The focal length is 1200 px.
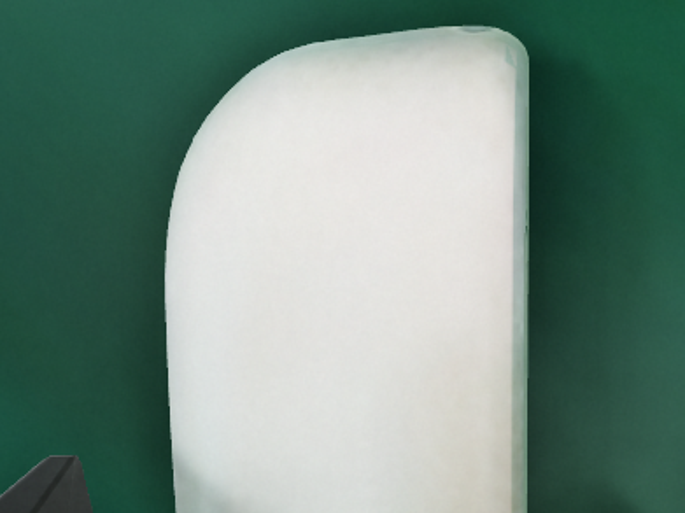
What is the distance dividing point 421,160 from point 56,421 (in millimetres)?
69

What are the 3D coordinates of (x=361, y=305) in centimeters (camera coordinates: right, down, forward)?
(0.2, 0.4, 10.9)

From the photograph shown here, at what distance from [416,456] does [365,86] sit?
35mm

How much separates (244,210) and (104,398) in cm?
5.0

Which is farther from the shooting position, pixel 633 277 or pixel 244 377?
pixel 633 277

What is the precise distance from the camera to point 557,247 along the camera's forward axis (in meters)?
0.143

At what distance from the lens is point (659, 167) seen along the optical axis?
0.139 m

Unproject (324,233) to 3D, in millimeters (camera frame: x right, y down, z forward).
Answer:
(-2, -2, 108)

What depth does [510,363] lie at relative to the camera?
0.109 meters

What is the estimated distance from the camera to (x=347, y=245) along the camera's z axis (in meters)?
0.108

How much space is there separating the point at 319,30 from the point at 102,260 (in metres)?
0.038

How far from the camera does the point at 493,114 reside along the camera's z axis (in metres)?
0.106

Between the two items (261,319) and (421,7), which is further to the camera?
(421,7)

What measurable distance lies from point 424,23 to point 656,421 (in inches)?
2.24

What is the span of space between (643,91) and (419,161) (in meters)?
0.043

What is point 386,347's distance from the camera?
11.0 cm

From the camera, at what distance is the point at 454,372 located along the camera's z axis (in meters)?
0.109

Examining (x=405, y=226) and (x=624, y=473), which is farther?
(x=624, y=473)

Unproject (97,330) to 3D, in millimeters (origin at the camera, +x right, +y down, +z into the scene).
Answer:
(-30, 9, 148)

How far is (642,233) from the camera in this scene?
0.142 metres

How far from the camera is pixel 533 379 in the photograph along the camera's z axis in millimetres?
147
